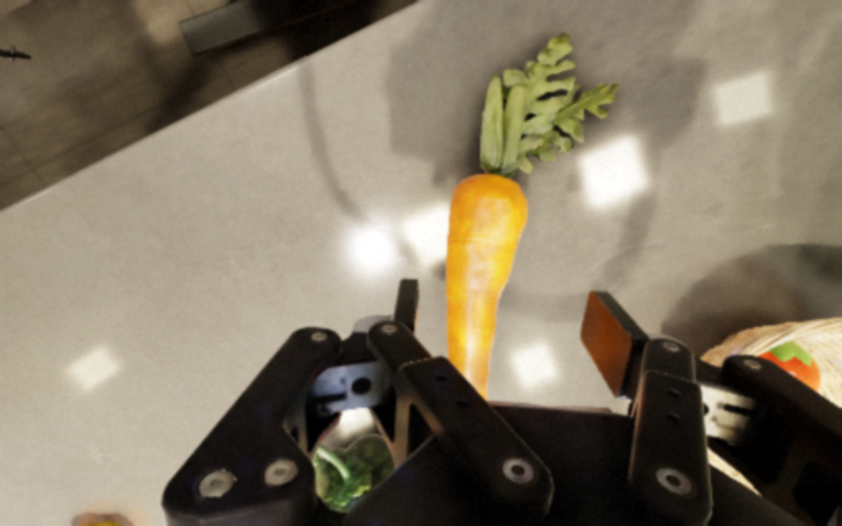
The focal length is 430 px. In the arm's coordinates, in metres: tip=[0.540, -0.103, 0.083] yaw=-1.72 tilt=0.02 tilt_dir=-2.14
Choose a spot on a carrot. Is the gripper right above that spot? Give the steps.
Carrot: pixel (482, 250)
Going straight down, the gripper lands at: (485, 262)
Gap right in the picture ≈ -0.002 m
Gap up in the picture ≈ 0.006 m
Picture right, in the arm's axes = (cos(yaw), sin(yaw)) = (cos(-1.72), sin(-1.72)) = (-0.149, -0.989)
Picture up, in the arm's axes = (-sin(yaw), cos(yaw)) = (0.989, -0.149)
Move = gap right × picture right + gap up × picture up = -0.002 × (-0.149, -0.989) + 0.006 × (0.989, -0.149) = (0.006, 0.001) m
Goal = tip + move = (0.540, -0.103) + (0.006, 0.001) = (0.546, -0.102) m
Length of the move = √(0.006² + 0.001²) = 0.006 m
Lined up (within 0.02 m)? 0.006 < 0.02, so yes
